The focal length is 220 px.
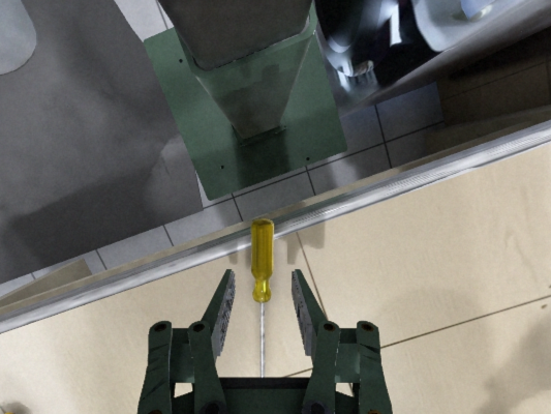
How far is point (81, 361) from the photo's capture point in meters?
0.239

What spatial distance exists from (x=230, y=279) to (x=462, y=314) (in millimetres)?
261

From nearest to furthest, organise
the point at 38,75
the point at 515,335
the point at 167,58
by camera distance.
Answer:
1. the point at 515,335
2. the point at 167,58
3. the point at 38,75

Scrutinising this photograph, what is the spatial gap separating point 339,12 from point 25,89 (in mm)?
1410

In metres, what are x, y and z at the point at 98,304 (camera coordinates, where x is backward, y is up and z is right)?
(-0.228, -0.107, -0.195)

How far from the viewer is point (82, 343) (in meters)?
0.235

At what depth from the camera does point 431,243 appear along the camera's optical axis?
23.8 centimetres

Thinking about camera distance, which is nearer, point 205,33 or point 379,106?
point 205,33

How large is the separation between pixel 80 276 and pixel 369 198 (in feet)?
4.812

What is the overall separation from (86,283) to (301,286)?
880mm

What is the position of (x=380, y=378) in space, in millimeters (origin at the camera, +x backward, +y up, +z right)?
(-90, -68, 41)

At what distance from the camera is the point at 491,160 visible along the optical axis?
0.225 metres

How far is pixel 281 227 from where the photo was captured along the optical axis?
0.226 m

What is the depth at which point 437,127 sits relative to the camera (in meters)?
1.136

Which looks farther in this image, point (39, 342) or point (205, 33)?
point (39, 342)

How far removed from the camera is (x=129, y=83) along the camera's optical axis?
993 mm

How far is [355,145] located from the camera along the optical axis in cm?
112.6
